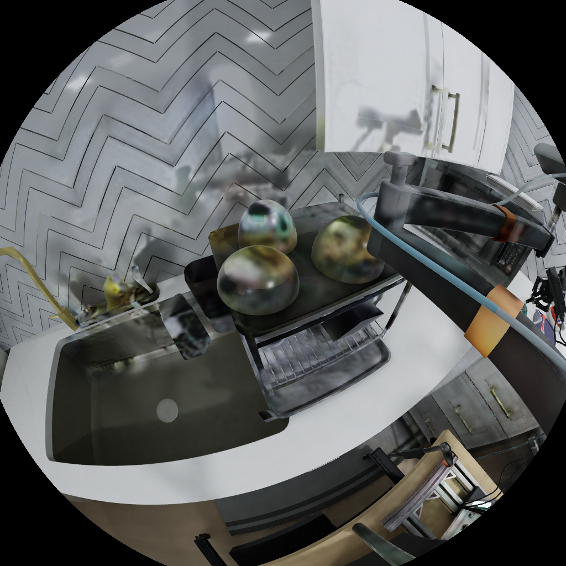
[INFO] camera range to pixel x=277, y=206: 11.4 inches
[INFO] camera range to the drawer near x=461, y=416: 20.8 inches
[INFO] camera range to pixel x=384, y=435: 36.6 inches
[INFO] camera range to the glossy rounded dome near x=261, y=271: 8.7 inches
[INFO] camera range to pixel x=396, y=389: 14.2 inches
[INFO] camera range to pixel x=282, y=193: 24.3 inches
